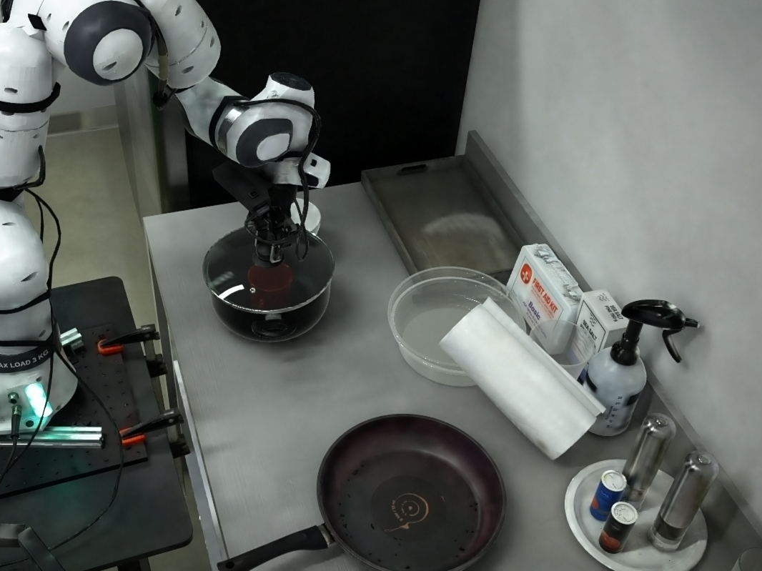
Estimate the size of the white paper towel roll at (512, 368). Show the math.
Physical size ≈ 28.0 cm
Endpoints: (462, 318), (581, 437)
Size in the image = √((581 − 462)² + (437 − 318)²) = 168 px
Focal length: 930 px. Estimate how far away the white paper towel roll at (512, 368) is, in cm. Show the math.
Depth = focal length × physical size ÷ size in the image = 930 × 28.0 ÷ 168 = 155.0 cm
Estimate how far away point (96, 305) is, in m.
1.738
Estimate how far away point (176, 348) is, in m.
1.821
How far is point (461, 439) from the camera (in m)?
1.621
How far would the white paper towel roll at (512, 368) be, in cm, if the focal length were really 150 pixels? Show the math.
Depth = focal length × physical size ÷ size in the image = 150 × 28.0 ÷ 168 = 25.0 cm
